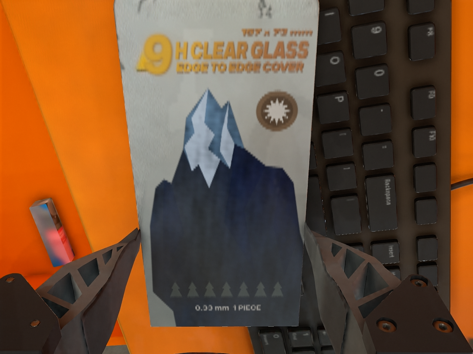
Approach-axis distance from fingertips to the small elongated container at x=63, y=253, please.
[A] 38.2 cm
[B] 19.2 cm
[B] 19.2 cm
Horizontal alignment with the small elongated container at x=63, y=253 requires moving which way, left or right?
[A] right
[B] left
[B] left
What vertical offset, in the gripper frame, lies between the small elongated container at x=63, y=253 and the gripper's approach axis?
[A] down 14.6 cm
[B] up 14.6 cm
[A] down 14.6 cm
